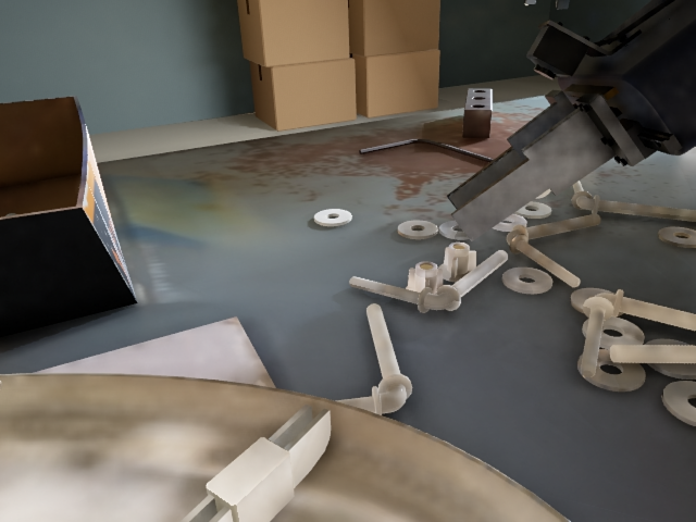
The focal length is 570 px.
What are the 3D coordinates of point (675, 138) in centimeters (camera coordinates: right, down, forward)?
(13.6, -5.1, 23.7)

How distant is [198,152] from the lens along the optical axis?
2.010 ft

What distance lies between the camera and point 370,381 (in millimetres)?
266

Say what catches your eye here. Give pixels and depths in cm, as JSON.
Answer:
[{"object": "washer", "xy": [675, 390], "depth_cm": 24.8}]

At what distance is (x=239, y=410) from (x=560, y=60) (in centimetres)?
23.3

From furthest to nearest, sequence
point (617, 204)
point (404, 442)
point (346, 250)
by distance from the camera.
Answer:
point (617, 204), point (346, 250), point (404, 442)

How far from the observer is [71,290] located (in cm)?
31.4

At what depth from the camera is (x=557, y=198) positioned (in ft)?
1.513

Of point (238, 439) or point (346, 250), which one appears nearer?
point (238, 439)

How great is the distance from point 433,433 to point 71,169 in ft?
1.498

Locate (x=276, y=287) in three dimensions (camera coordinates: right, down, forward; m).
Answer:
(-0.043, 0.016, 0.347)

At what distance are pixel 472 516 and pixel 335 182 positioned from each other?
0.371 m

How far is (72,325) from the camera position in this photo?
317mm

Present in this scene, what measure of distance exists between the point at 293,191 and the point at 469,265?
0.199m

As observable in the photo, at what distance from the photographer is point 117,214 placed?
1.515 feet

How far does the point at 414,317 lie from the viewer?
1.027 feet

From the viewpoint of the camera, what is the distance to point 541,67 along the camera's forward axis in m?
0.303

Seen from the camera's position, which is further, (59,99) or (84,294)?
(59,99)
